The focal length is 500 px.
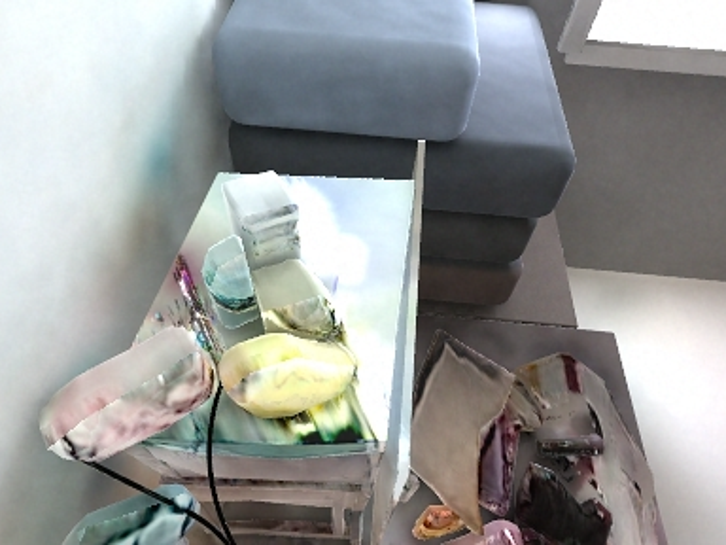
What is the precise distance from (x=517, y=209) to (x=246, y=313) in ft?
1.702

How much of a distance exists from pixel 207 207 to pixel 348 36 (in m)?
0.289

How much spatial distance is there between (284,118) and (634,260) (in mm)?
1359

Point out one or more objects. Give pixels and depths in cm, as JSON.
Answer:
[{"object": "dark cylinder", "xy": [568, 443], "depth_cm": 83.6}, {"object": "black cords", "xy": [208, 447], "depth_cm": 37.6}, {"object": "beige paper bag", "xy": [452, 390], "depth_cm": 85.0}]

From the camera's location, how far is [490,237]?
85.4cm

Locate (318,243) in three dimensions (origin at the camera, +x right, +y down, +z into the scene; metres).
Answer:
(-0.046, -0.031, 0.514)

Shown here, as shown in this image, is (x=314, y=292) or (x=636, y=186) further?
(x=636, y=186)

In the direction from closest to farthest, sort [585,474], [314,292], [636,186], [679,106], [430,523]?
[314,292] < [430,523] < [585,474] < [679,106] < [636,186]

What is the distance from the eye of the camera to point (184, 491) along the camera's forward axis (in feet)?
1.247

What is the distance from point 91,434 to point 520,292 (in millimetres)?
884

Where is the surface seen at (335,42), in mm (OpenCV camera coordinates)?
(-35, -290, 625)

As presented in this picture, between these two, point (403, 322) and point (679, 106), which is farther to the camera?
point (679, 106)

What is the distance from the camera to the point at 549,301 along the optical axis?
1.045m

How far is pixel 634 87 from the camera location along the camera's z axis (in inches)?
44.93

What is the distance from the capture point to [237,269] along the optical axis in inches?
15.56

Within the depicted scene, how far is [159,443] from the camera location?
0.394 m

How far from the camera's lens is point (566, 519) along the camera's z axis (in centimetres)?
75.4

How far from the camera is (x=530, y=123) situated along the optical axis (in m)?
0.753
